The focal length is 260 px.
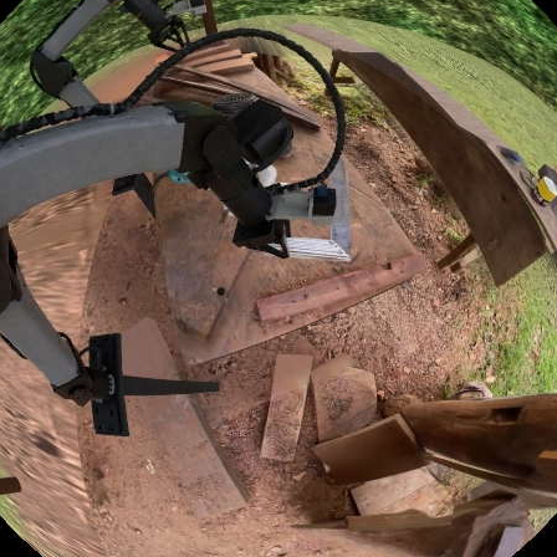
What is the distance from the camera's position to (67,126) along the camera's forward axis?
0.396 feet

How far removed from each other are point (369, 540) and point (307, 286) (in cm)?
63.9

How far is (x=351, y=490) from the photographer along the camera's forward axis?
85.3cm

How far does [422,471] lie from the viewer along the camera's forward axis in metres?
0.84

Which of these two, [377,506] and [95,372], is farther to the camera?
[377,506]

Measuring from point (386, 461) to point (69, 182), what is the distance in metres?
1.11

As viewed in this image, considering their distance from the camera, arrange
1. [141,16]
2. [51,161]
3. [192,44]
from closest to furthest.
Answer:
[51,161] → [192,44] → [141,16]

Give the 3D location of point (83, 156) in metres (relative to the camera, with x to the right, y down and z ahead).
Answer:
(-0.145, -0.090, 0.136)

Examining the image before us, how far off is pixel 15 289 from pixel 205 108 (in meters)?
0.24

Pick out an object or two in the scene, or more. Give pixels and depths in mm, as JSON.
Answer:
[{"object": "brown board", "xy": [393, 453], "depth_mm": 705}, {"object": "short plank", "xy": [281, 405], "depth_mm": 1026}, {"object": "reddish-brown wooden plank", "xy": [326, 296], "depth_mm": 442}, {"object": "dark wood strip", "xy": [302, 111], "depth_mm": 672}]

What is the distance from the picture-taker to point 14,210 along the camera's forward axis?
0.357ft

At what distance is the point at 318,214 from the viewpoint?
32.6 centimetres

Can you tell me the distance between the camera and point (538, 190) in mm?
555

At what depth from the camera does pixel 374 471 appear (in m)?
0.75

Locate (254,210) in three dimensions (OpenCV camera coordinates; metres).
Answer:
(-0.031, -0.087, 0.321)

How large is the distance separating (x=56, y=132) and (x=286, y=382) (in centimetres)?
112.5

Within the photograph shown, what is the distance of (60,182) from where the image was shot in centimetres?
13.3
